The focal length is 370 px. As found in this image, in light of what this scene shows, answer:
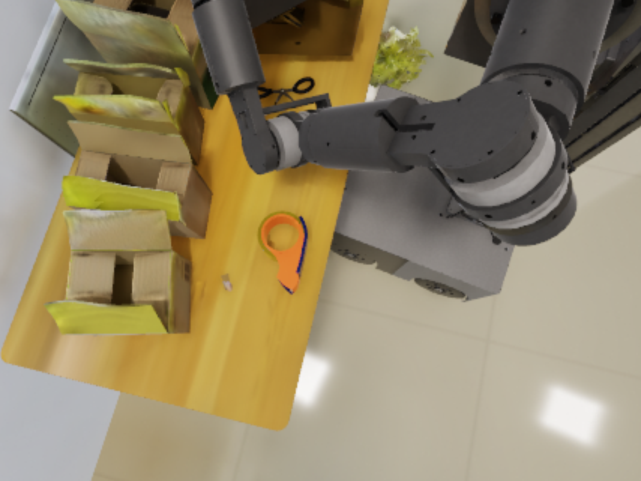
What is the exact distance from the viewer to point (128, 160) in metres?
0.698

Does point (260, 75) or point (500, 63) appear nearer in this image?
point (500, 63)

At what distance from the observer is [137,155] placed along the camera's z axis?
67.9 centimetres

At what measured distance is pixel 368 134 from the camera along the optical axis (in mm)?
379

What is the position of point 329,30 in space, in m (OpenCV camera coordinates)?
(0.015, -0.419, 0.785)

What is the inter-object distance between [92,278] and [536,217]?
694mm

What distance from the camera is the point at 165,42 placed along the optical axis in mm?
692

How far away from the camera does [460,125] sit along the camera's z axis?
0.328m

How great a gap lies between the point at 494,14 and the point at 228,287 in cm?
60.5

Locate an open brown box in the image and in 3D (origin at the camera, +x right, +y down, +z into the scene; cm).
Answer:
(117, 251), at (-37.4, 2.2, 67.7)

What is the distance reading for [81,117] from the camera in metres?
0.697

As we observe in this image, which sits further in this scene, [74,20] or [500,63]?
[74,20]

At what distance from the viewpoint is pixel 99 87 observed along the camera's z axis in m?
0.708

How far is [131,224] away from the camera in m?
0.651

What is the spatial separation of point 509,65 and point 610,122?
0.501m

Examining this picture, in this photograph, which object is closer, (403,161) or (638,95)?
(403,161)

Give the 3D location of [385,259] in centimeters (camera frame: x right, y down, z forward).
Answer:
(21.0, 6.5, 124.5)

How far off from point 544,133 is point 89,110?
2.292ft
